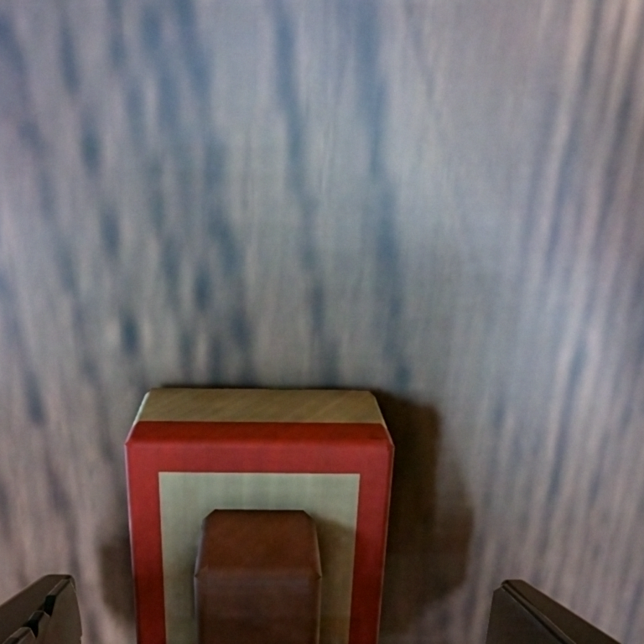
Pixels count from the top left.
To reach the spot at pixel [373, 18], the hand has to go right.
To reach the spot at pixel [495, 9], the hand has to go right.
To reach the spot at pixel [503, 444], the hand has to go right.
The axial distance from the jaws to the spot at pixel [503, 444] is 1.0 cm.
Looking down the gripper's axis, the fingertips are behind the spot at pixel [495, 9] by 1.1 cm.
